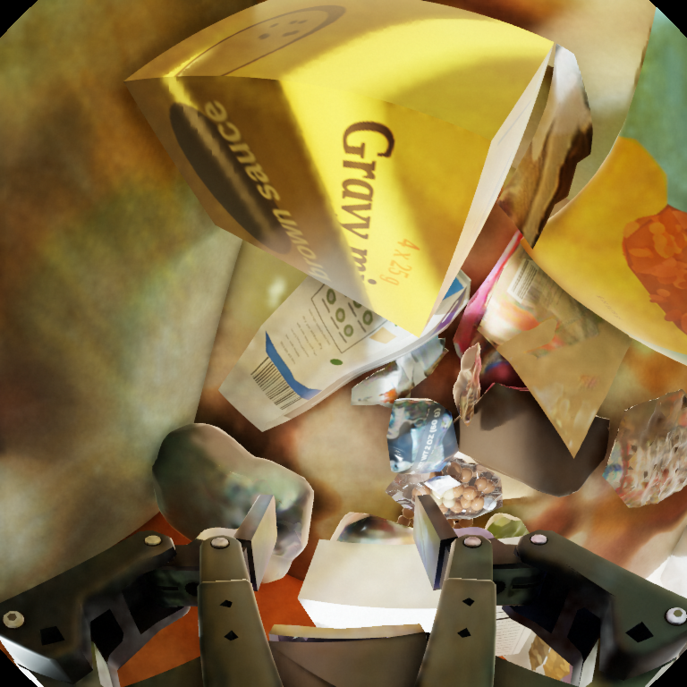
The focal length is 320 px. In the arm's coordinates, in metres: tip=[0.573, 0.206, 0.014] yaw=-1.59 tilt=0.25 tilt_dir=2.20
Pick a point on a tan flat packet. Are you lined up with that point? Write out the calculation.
Tan flat packet: at (572, 377)
Going straight down, the gripper lands at: (373, 432)
Gap right in the image ~ 0.129 m
Gap up in the image ~ 0.046 m
Image right, in the arm's axes = (cos(yaw), sin(yaw)) = (cos(-1.59), sin(-1.59)) = (-0.019, -1.000)
Image up, in the arm's axes = (-sin(yaw), cos(yaw)) = (1.000, -0.019)
Move = gap right * image right + gap up * image up = 0.129 * (-0.019, -1.000) + 0.046 * (1.000, -0.019) = (0.044, -0.130) m
Goal = tip + move = (0.573, 0.206) + (0.044, -0.130) = (0.617, 0.076) m
Length of the move = sqrt(0.044**2 + (-0.130)**2) = 0.137 m
Lined up (within 0.02 m)? 0.137 >= 0.02, so no
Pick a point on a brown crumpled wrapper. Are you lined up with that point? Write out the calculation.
Brown crumpled wrapper: at (462, 389)
Going straight down, the gripper lands at: (373, 432)
Gap right in the image ~ 0.053 m
Gap up in the image ~ 0.042 m
Image right, in the arm's axes = (cos(yaw), sin(yaw)) = (cos(-1.59), sin(-1.59)) = (-0.019, -1.000)
Image up, in the arm's axes = (-sin(yaw), cos(yaw)) = (1.000, -0.019)
Move = gap right * image right + gap up * image up = 0.053 * (-0.019, -1.000) + 0.042 * (1.000, -0.019) = (0.041, -0.054) m
Goal = tip + move = (0.573, 0.206) + (0.041, -0.054) = (0.614, 0.152) m
Length of the move = sqrt(0.041**2 + (-0.054)**2) = 0.068 m
Lined up (within 0.02 m)? 0.068 >= 0.02, so no
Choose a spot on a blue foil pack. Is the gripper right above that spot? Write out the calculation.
Blue foil pack: at (430, 437)
Going straight down, the gripper lands at: (373, 432)
Gap right in the image ~ 0.038 m
Gap up in the image ~ 0.012 m
Image right, in the arm's axes = (cos(yaw), sin(yaw)) = (cos(-1.59), sin(-1.59)) = (-0.019, -1.000)
Image up, in the arm's axes = (-sin(yaw), cos(yaw)) = (1.000, -0.019)
Move = gap right * image right + gap up * image up = 0.038 * (-0.019, -1.000) + 0.012 * (1.000, -0.019) = (0.011, -0.038) m
Goal = tip + move = (0.573, 0.206) + (0.011, -0.038) = (0.584, 0.168) m
Length of the move = sqrt(0.011**2 + (-0.038)**2) = 0.040 m
Lined up (within 0.02 m)? 0.040 >= 0.02, so no
